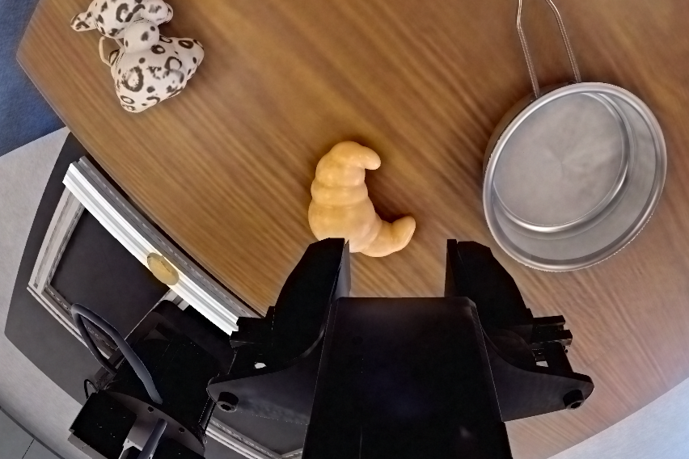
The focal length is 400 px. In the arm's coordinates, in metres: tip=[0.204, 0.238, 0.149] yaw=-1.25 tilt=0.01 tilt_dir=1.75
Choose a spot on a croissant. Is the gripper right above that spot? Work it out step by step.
Croissant: pixel (337, 183)
Going straight down, the gripper lands at: (399, 186)
Gap right in the image ≈ -0.030 m
Gap up in the image ≈ 0.012 m
Image right, in the arm's axes = (cos(yaw), sin(yaw)) = (cos(-1.25), sin(-1.25)) = (0.315, -0.949)
Image up, in the arm's axes = (-sin(yaw), cos(yaw)) = (0.949, 0.315)
Move = gap right · image right + gap up · image up = -0.030 · (0.315, -0.949) + 0.012 · (0.949, 0.315) = (0.002, 0.032) m
Target = tip + move = (0.204, 0.238) + (0.002, 0.032) = (0.206, 0.270) m
Distance to move = √(0.002² + 0.032²) = 0.032 m
Lined up (within 0.02 m)? 0.032 ≥ 0.02, so no
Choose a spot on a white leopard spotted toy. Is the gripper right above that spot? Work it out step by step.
White leopard spotted toy: pixel (116, 15)
Going straight down, the gripper lands at: (399, 186)
Gap right in the image ≈ -0.129 m
Gap up in the image ≈ 0.100 m
Image right, in the arm's axes = (cos(yaw), sin(yaw)) = (cos(-1.25), sin(-1.25)) = (0.315, -0.949)
Image up, in the arm's axes = (-sin(yaw), cos(yaw)) = (0.949, 0.315)
Move = gap right · image right + gap up · image up = -0.129 · (0.315, -0.949) + 0.100 · (0.949, 0.315) = (0.054, 0.154) m
Target = tip + move = (0.204, 0.238) + (0.054, 0.154) = (0.258, 0.392) m
Distance to move = √(0.054² + 0.154²) = 0.163 m
Lined up (within 0.02 m)? 0.163 ≥ 0.02, so no
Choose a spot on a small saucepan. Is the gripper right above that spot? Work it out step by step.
Small saucepan: pixel (545, 157)
Going straight down, the gripper lands at: (399, 186)
Gap right in the image ≈ 0.077 m
Gap up in the image ≈ 0.018 m
Image right, in the arm's axes = (cos(yaw), sin(yaw)) = (cos(-1.25), sin(-1.25)) = (0.315, -0.949)
Image up, in the arm's axes = (-sin(yaw), cos(yaw)) = (0.949, 0.315)
Move = gap right · image right + gap up · image up = 0.077 · (0.315, -0.949) + 0.018 · (0.949, 0.315) = (0.041, -0.067) m
Target = tip + move = (0.204, 0.238) + (0.041, -0.067) = (0.245, 0.171) m
Distance to move = √(0.041² + (-0.067)²) = 0.079 m
Lined up (within 0.02 m)? 0.079 ≥ 0.02, so no
